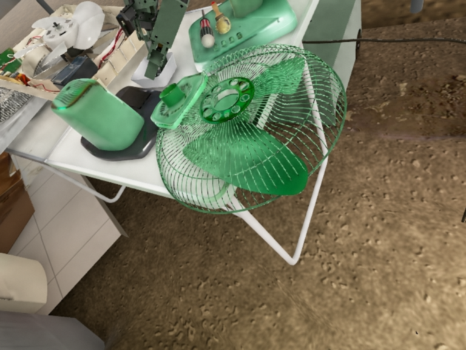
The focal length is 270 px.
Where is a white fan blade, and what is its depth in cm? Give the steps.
Location: (80, 34)
Endpoints: (14, 54), (104, 17)
Size in pixels = sqrt((104 - 14)^2 + (54 - 17)^2) = 97 px
True size ≈ 28.2 cm
Distance from the camera = focal length * true size / size in pixels = 270 * 28.2 / 97 = 78.5 cm
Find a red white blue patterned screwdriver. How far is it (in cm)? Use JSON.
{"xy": [207, 37], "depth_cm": 59.6}
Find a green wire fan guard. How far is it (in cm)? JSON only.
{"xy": [238, 103], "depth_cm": 42.7}
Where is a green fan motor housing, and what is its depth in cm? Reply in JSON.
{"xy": [90, 99], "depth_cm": 49.6}
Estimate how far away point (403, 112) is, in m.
1.134
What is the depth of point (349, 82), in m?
1.333
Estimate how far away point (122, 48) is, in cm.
73.7
